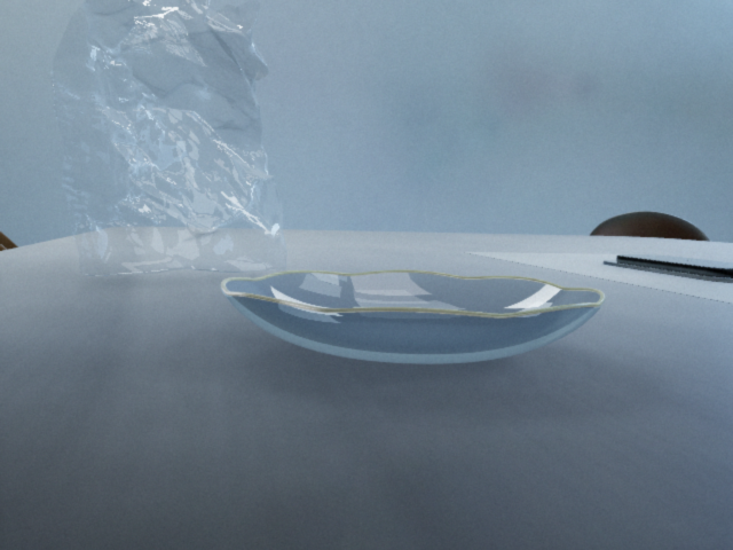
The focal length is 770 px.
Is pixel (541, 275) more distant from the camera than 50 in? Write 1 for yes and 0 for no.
0
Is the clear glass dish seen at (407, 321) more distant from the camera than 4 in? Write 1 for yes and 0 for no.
1
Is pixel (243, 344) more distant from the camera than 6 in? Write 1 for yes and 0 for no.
1
